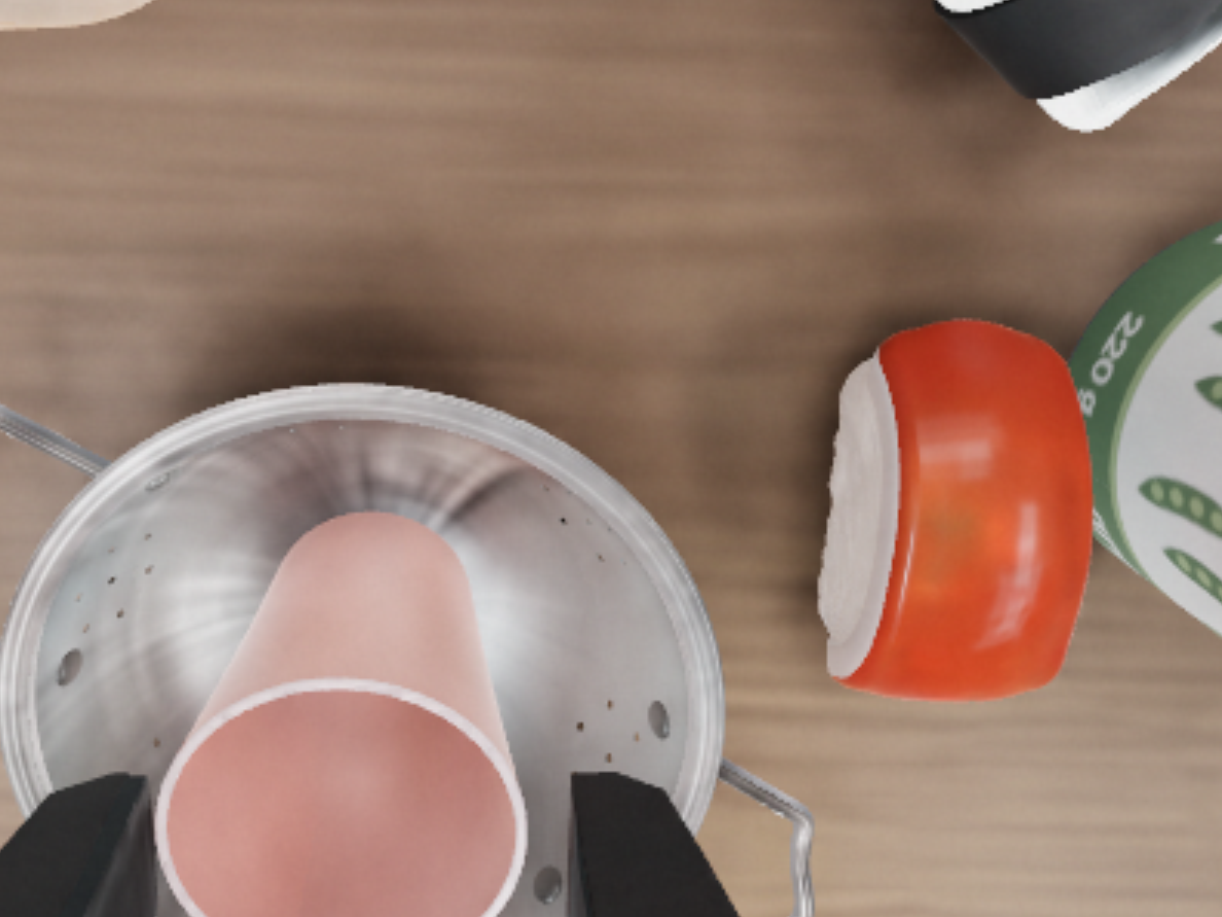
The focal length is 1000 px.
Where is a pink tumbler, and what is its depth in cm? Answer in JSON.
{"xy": [390, 859], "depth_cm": 13.7}
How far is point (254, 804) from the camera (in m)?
0.14
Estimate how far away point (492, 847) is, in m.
0.13
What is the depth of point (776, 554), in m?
0.17
